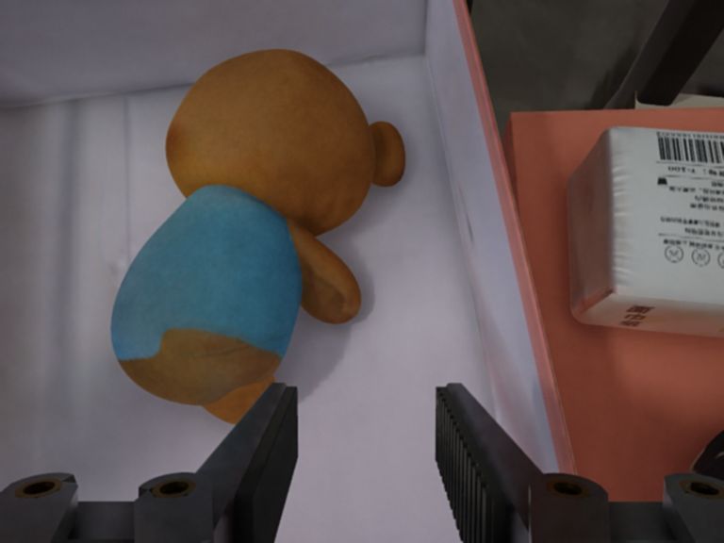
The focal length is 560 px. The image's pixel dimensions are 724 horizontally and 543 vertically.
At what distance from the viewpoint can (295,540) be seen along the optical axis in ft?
0.913

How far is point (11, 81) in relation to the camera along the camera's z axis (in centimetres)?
34.8

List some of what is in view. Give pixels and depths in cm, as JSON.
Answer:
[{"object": "brown plush bear", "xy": [262, 142], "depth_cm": 26.9}]

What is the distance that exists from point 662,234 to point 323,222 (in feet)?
0.528

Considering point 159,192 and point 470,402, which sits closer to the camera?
point 470,402

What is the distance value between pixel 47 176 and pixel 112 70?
3.09 inches

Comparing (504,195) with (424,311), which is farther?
(424,311)

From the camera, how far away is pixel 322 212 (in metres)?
0.294

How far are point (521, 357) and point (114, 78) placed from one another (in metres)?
0.303

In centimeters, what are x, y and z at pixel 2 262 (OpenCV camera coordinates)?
(-21.6, -0.5, 33.5)

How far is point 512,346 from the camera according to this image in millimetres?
233

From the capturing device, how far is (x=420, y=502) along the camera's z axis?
11.04 inches

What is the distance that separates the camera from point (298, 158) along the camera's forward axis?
274 mm

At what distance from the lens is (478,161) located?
0.251 meters

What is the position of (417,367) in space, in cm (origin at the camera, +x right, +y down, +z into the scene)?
(3.0, 5.2, 30.2)

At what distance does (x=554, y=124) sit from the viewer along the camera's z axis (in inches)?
12.23

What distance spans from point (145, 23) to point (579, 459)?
32.4 cm

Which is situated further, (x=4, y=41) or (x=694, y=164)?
(x=4, y=41)
